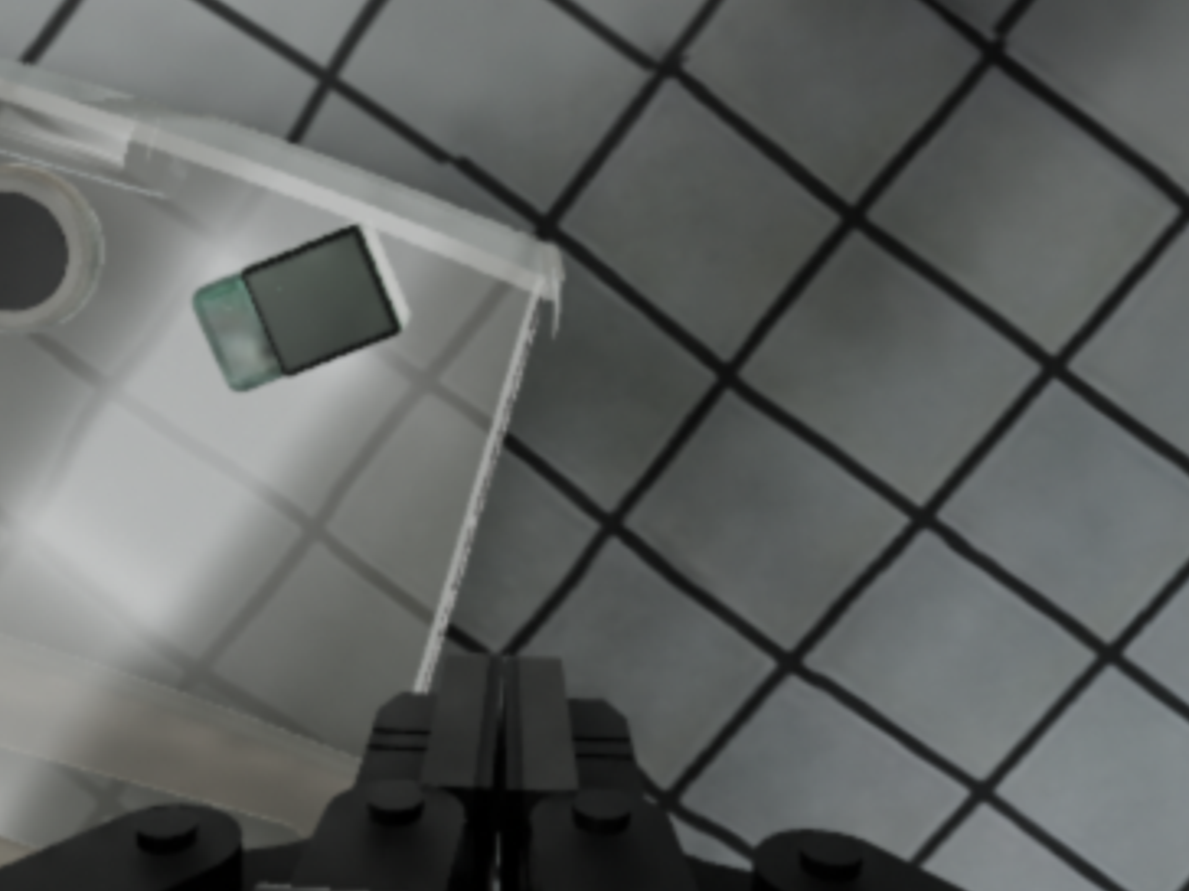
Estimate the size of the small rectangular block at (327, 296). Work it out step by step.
Physical size ~ 3.3 cm
Endpoints: (209, 344), (391, 271)
Size in the image = sqrt((391 - 209)**2 + (344 - 271)**2) = 196 px
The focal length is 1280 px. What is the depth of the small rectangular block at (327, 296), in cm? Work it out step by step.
Distance = focal length * physical size / size in the image = 1280 * 3.3 / 196 = 21.6 cm
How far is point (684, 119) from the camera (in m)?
0.240
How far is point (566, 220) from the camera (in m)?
0.244
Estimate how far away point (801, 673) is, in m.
0.258
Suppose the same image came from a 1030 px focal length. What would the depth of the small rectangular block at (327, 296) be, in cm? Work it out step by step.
Distance = focal length * physical size / size in the image = 1030 * 3.3 / 196 = 17.3 cm
